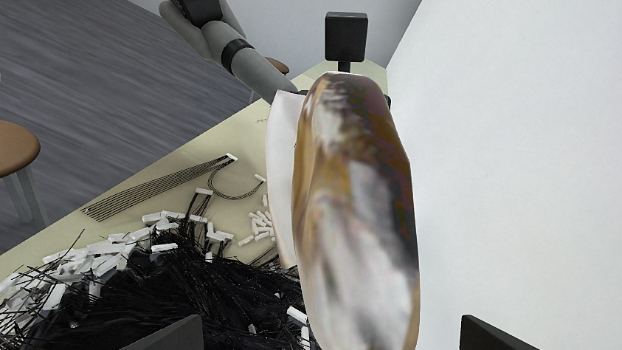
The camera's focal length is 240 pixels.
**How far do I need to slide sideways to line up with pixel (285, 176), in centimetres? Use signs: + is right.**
-3.2

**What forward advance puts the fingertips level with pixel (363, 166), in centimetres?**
2.5

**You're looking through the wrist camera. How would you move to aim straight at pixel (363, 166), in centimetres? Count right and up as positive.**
[1.2, 5.2]

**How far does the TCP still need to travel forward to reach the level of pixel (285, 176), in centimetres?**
8.8

